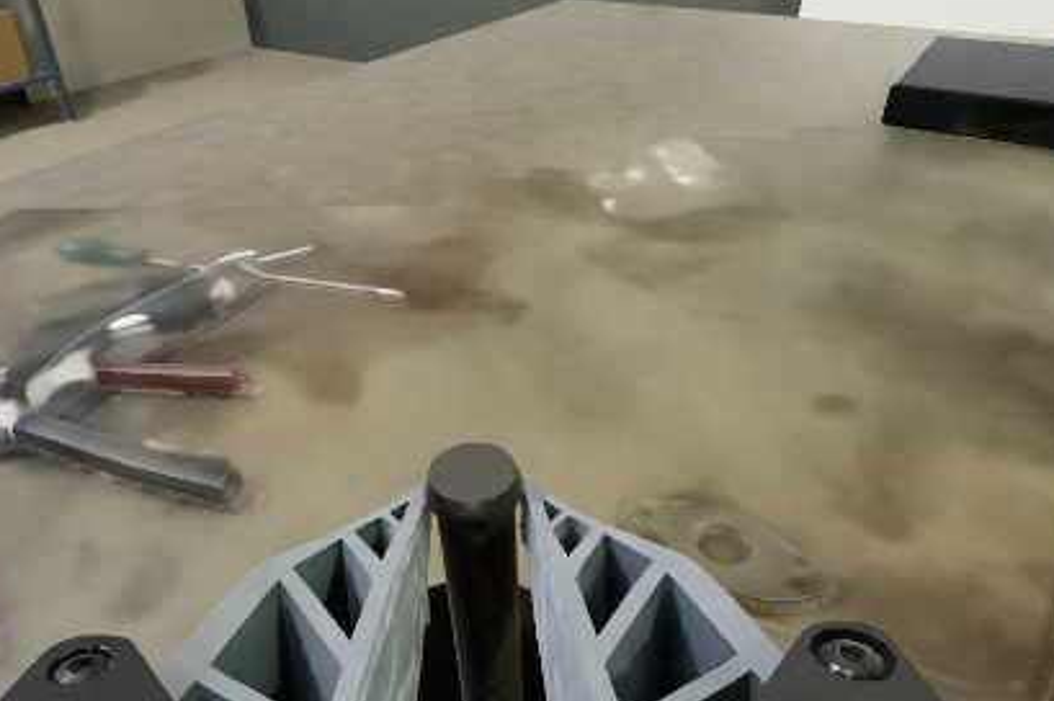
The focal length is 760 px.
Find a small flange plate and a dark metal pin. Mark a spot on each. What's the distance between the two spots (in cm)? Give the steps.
Small flange plate: pixel (782, 586), depth ~ 29.4 cm
Dark metal pin: pixel (483, 506), depth ~ 10.4 cm
Difference across the image ~ 13.8 cm
Depth difference = 29.4 - 10.4 = 19.0 cm
Total distance = sqrt(difference across the image**2 + depth difference**2) = sqrt(13.8**2 + 19.0**2) = 23.5 cm
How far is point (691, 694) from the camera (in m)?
0.063
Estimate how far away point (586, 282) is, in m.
0.509
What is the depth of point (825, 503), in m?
0.335
